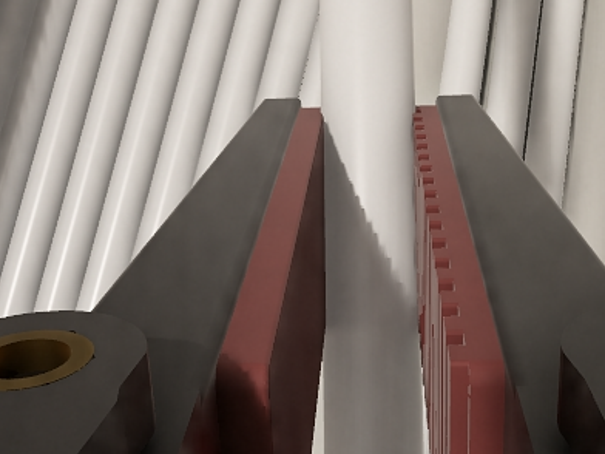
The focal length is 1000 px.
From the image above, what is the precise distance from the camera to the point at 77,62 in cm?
28.7

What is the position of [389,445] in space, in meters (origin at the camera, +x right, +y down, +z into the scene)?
(0.009, 0.023, 0.106)

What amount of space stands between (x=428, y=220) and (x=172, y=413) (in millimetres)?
36

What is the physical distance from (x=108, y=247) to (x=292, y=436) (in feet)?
0.699

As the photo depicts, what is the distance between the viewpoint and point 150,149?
0.281 metres

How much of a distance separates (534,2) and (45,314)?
0.246 meters

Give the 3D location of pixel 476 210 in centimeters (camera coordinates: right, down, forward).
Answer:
(1.4, -0.1, 7.8)

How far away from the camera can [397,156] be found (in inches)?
4.42

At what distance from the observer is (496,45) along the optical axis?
0.276m

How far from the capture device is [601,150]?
0.275 meters

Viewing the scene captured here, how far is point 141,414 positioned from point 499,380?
0.021 meters

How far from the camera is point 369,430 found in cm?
10.6

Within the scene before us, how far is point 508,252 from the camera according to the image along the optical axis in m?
0.069

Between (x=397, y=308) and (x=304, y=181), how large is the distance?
0.080 feet

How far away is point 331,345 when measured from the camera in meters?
0.110

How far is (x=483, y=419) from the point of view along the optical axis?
5.6 cm

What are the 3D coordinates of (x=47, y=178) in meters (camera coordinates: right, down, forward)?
(-0.070, -0.013, 0.282)
